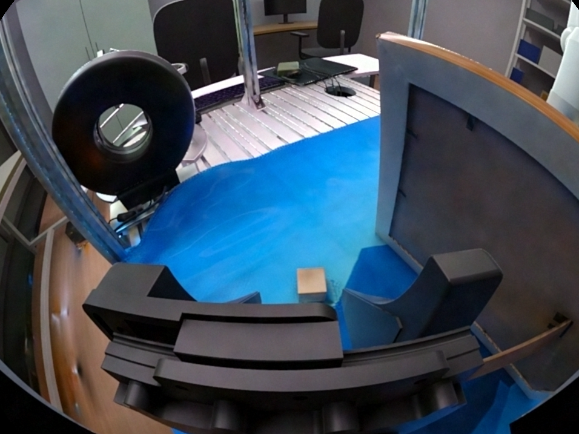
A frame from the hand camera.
- What's the depth to the small wooden cube at 307,292 in millimeters?
= 244
- What's the depth to the spot at 254,123 in millimeters?
= 538
- What's the depth to the olive-green block at 289,71 in millimeters?
= 716
- What's the depth to the spot at 143,187 in millimeters?
= 356
- What's the depth to the spot at 442,263 in millimeters?
= 48
- What's the depth to the spot at 208,143 in millimeters?
= 492
- Estimate how far from the lens the spot at 364,268 is. Report lengths in millimeters.
= 291
